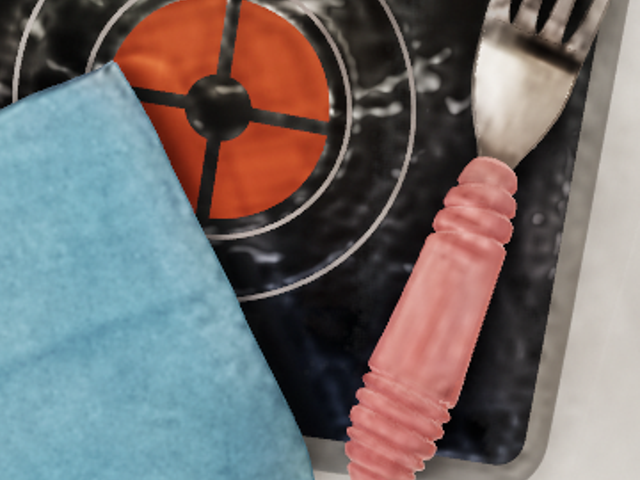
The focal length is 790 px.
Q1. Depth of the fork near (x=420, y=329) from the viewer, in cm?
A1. Roughly 17.0 centimetres.

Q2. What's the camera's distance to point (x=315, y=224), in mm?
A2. Roughly 188 millimetres.

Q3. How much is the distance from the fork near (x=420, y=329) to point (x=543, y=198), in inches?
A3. Roughly 1.9 inches.

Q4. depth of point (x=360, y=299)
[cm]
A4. Roughly 18.7 centimetres.

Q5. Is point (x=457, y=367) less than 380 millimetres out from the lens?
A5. Yep.

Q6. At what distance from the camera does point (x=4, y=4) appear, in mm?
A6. Roughly 188 millimetres.

